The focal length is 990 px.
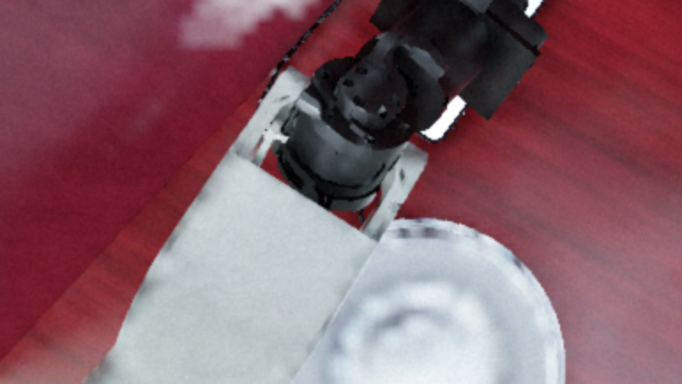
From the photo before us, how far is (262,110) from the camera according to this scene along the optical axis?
1.729 ft

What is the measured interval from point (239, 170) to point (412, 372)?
0.23m

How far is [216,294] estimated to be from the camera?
0.50 m

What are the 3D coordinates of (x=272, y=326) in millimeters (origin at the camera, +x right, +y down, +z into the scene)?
(-33, 66, 498)

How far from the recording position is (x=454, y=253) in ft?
2.10

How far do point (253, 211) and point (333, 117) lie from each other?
0.06m

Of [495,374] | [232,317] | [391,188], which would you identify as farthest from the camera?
[495,374]

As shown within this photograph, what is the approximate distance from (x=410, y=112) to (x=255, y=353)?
151 millimetres

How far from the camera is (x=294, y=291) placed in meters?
0.50

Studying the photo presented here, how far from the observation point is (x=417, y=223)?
25.15 inches

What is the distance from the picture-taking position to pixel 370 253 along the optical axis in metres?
0.51

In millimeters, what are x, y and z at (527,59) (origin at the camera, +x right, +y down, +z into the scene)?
(114, -81, 598)

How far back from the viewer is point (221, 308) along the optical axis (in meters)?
0.50

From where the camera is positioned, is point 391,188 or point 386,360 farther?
point 386,360

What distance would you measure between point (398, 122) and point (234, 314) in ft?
0.43

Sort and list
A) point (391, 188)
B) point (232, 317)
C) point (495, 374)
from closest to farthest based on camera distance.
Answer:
1. point (232, 317)
2. point (391, 188)
3. point (495, 374)

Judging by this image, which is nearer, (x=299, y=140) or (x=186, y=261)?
(x=186, y=261)

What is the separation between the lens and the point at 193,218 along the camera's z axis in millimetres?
501

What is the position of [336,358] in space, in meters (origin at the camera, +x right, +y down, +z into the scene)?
(-0.003, 0.111, 0.667)

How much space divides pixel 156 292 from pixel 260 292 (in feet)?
0.17

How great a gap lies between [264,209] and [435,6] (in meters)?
0.18

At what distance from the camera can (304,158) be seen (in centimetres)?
53.5

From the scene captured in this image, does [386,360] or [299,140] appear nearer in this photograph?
[299,140]
